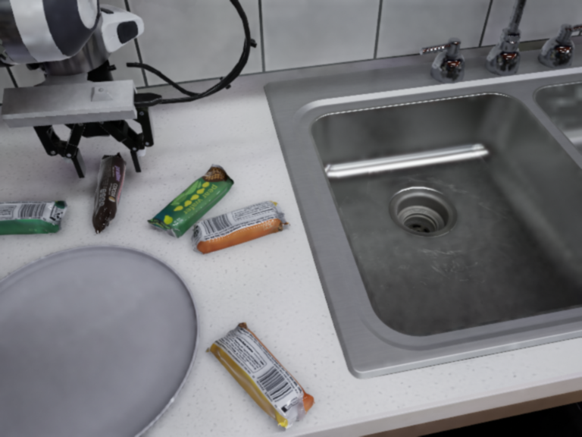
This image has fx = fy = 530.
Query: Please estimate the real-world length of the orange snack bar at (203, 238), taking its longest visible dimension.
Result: 12.1 cm
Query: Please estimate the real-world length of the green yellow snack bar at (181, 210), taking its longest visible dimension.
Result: 11.9 cm
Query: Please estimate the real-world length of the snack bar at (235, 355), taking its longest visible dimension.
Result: 11.4 cm
